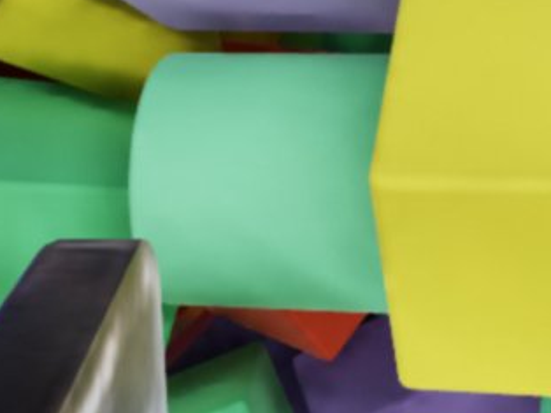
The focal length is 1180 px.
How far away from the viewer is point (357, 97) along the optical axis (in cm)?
14.9

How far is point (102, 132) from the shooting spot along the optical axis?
0.598 ft

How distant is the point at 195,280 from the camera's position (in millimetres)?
157

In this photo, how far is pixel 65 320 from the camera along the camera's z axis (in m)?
0.066

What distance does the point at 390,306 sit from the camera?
0.423 feet

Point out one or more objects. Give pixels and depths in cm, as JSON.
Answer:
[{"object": "yellow cube", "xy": [544, 224], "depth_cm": 11.4}]

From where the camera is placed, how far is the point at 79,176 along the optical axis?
6.59 inches

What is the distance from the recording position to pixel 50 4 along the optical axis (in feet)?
0.579

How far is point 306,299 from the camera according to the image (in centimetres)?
15.7
